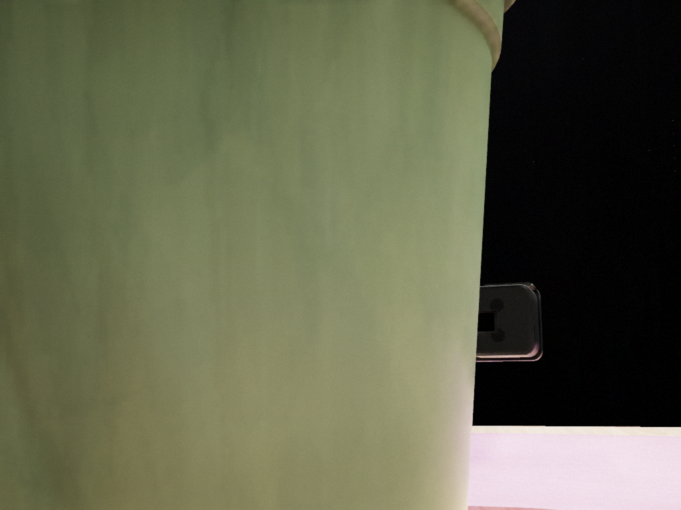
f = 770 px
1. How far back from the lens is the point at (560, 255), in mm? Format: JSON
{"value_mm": 1563}
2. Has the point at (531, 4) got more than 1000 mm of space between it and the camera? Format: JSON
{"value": true}
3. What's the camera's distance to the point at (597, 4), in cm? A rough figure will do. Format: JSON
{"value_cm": 161}
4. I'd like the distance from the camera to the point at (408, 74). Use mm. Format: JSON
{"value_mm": 176}
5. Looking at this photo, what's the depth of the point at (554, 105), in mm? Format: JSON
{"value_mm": 1588}
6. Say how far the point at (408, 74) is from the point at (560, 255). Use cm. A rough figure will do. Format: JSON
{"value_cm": 145}
